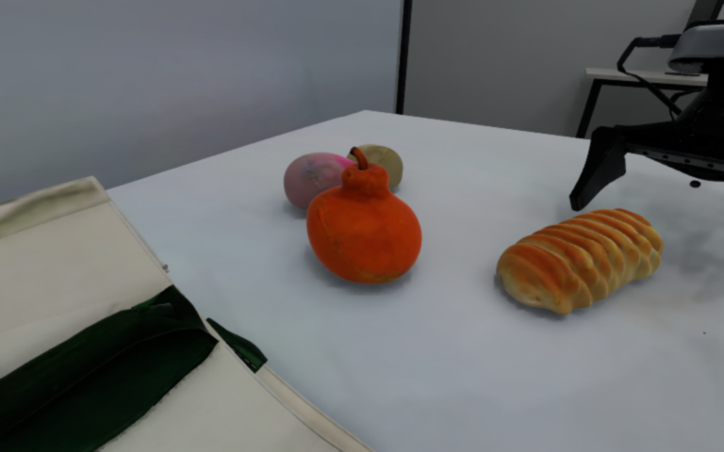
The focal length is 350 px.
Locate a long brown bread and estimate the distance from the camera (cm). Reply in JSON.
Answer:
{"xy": [561, 280], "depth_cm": 22.3}

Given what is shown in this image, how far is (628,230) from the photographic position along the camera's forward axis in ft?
0.85

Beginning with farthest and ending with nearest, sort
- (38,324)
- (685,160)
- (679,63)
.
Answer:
(685,160) → (679,63) → (38,324)

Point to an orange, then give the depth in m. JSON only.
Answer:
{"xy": [373, 246], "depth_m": 0.231}

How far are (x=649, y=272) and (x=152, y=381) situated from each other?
0.32m

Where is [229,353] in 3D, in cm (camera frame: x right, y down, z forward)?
(-5.4, 5.2, 14.5)

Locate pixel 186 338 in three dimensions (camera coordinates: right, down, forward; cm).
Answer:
(-7.0, 4.5, 14.0)

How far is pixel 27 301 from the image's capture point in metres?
0.13

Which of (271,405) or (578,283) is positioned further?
(578,283)

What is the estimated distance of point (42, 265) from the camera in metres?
0.14

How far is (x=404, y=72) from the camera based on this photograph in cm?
126.7

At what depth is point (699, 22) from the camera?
0.825 feet

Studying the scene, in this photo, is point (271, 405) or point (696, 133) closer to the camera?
point (271, 405)

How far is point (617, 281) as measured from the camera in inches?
9.54

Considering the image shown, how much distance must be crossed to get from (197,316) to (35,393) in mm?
53

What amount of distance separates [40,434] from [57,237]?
0.07 m

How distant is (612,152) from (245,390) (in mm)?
341

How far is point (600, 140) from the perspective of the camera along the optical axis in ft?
1.03

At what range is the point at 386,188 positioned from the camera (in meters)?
0.25
